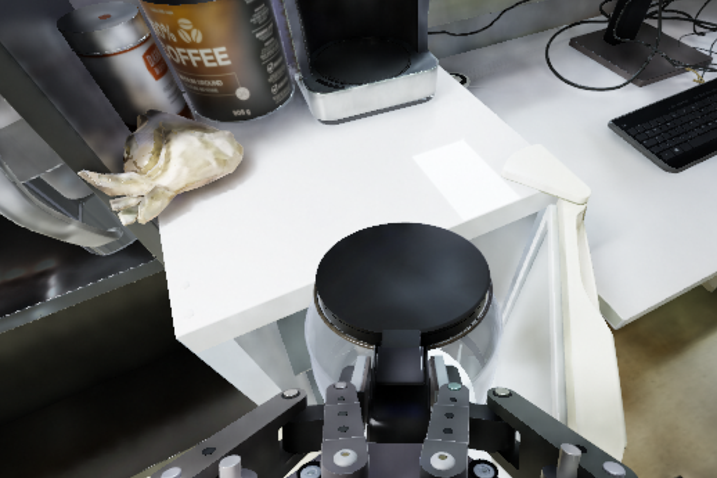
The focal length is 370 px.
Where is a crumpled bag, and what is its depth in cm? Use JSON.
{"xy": [154, 154], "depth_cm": 42.1}
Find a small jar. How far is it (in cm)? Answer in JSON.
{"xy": [133, 68], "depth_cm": 44.6}
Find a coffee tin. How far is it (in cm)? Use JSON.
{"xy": [237, 49], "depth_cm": 47.8}
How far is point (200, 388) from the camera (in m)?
1.104
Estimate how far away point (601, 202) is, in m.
0.625
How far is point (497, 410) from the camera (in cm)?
13.8
